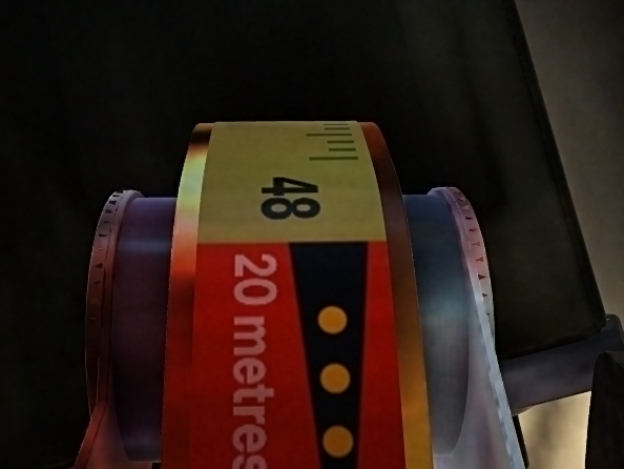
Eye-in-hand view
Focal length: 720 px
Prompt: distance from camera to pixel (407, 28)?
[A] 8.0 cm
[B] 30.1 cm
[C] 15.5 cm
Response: [C]

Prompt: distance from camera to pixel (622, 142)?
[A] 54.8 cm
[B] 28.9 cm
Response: [B]

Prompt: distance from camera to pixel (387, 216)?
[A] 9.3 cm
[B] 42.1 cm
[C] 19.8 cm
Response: [A]

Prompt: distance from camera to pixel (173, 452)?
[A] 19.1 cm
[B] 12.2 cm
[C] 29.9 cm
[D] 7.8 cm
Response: [D]

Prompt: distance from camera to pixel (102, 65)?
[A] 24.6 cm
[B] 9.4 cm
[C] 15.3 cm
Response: [C]

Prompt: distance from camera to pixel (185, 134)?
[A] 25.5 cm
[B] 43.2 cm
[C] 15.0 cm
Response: [C]

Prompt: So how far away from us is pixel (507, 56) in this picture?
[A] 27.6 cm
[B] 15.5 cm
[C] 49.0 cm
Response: [B]

